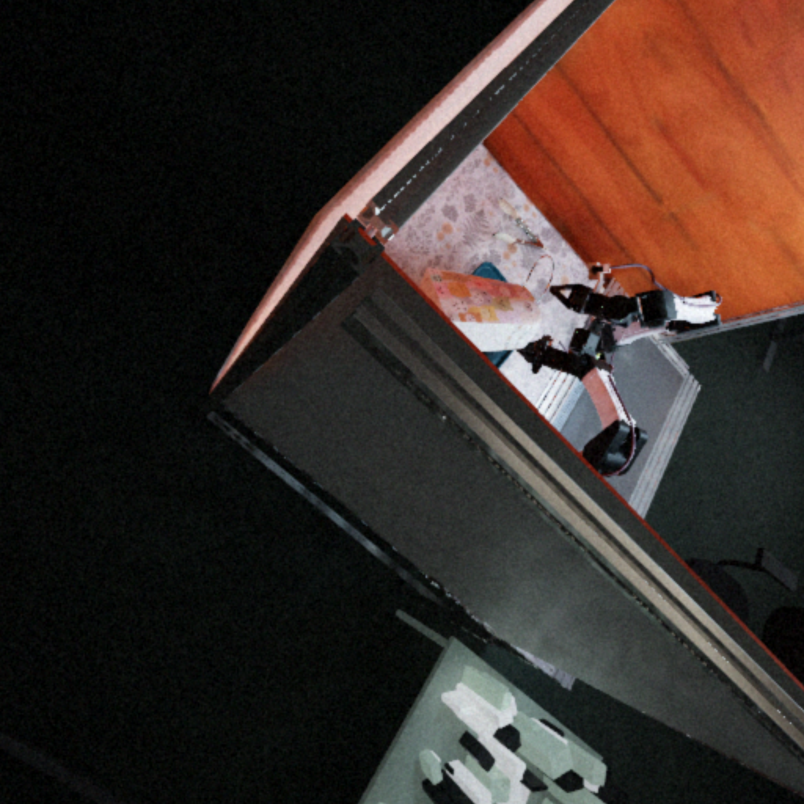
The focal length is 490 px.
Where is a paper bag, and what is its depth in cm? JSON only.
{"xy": [479, 308], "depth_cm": 125.9}
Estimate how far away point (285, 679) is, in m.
1.821
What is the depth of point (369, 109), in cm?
239.6
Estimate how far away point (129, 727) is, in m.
1.595
